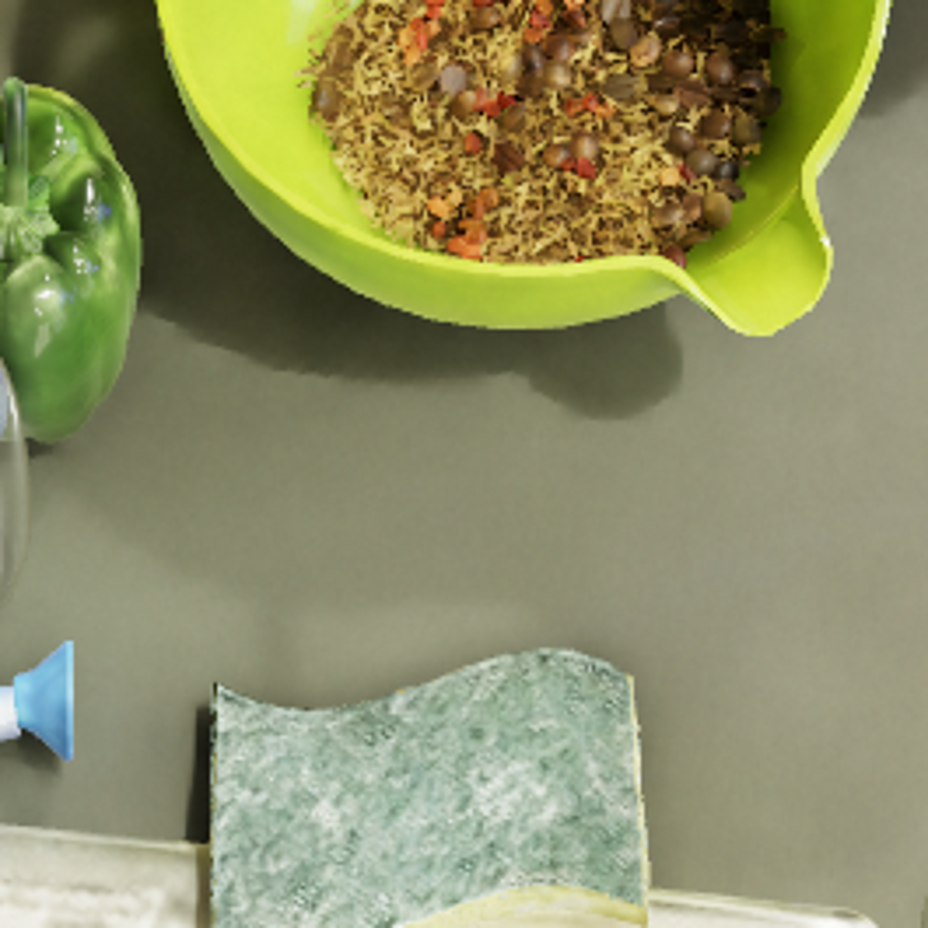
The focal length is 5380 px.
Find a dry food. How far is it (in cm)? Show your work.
Pixel: (607, 99)
Edge pixels: (312, 63), (780, 105)
Size in pixels = √((780 - 312)² + (105 - 63)²) = 470 px
Physical size ≈ 12.6 cm
Distance = focal length × physical size / size in pixels = 5380 × 12.6 / 470 = 144.2 cm
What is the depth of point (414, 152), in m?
1.428
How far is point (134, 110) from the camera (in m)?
1.453
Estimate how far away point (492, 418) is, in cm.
141.4
